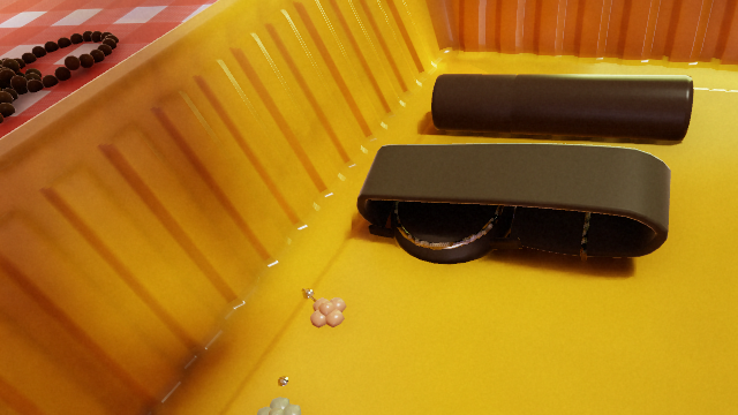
the depth at the dark bead strand seen at [47, 82]?

roughly 27.6 centimeters

the depth at the dark cylinder seen at [661, 107]?

roughly 14.7 centimeters

the depth at the point at [85, 210]?

roughly 11.0 centimeters

the depth at the black strap watch seen at [611, 211]?

roughly 11.0 centimeters

